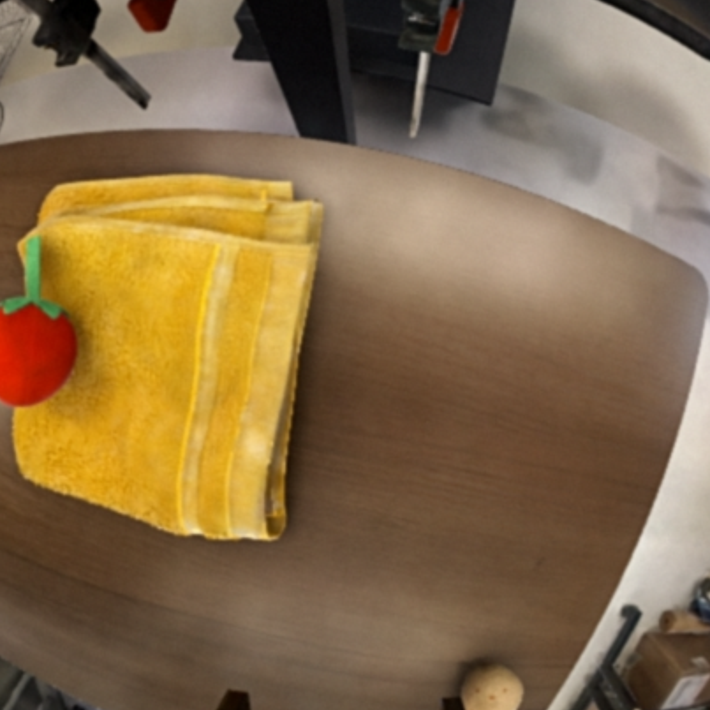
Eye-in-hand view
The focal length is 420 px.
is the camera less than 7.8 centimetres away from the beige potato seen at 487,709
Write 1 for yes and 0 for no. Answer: 0
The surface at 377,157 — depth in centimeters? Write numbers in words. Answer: Twenty centimetres
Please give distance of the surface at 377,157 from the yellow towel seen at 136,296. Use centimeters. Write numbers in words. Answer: Fourteen centimetres
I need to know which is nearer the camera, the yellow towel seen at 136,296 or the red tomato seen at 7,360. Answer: The red tomato
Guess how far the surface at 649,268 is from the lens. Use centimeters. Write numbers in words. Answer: Twenty centimetres
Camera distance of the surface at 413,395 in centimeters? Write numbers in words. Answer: Twenty-one centimetres
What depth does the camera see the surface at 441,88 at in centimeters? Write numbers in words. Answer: Seventy-two centimetres
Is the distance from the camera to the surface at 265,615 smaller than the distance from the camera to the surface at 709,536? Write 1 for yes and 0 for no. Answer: 1
